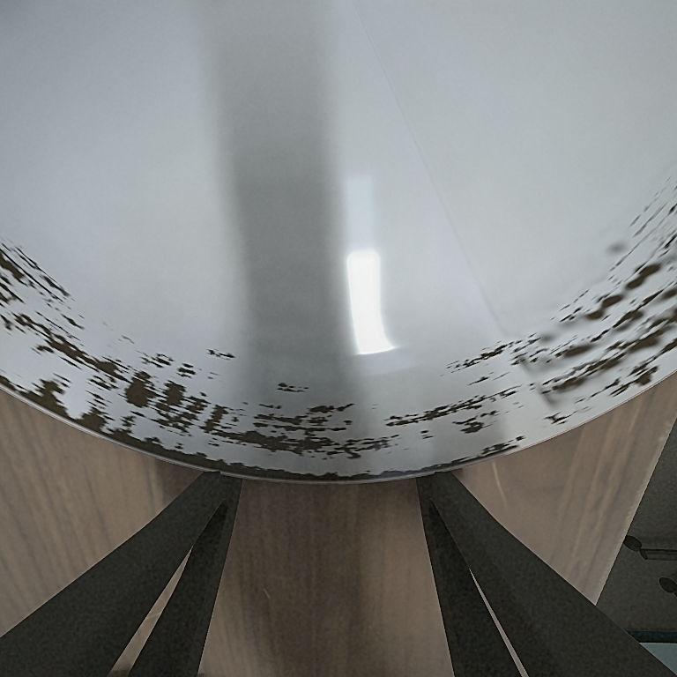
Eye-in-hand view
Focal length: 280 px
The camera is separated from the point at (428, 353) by 8.5 cm.
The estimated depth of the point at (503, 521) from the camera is 11.0 cm.
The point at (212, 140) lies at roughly 7.1 cm from the camera.
